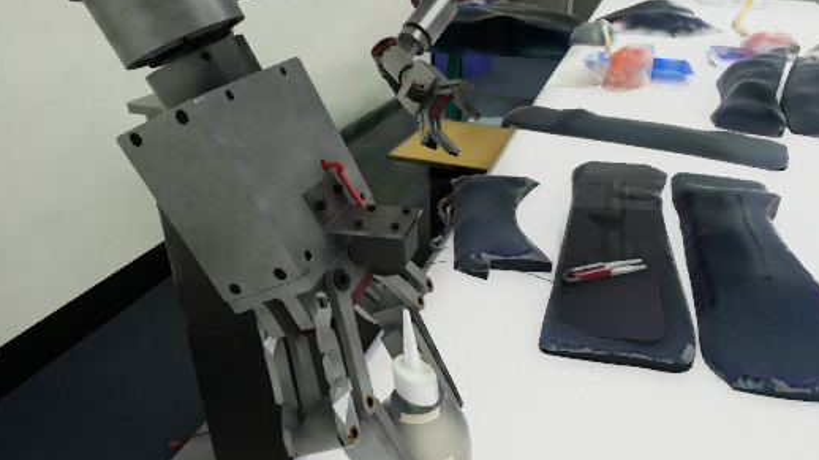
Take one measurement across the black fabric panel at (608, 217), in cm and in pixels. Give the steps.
Real size: about 11.5 cm
Endpoints: (571, 217), (656, 217)
Apparent size = 656 - 571 = 85 px
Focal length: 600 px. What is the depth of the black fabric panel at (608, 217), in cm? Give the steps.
Distance = focal length * real size / apparent size = 600 * 11.5 / 85 = 81.2 cm
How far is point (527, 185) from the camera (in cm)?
99.2
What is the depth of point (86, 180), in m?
1.70
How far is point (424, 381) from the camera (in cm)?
27.7
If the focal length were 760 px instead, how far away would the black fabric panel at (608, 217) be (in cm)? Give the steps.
Distance = focal length * real size / apparent size = 760 * 11.5 / 85 = 102.8 cm
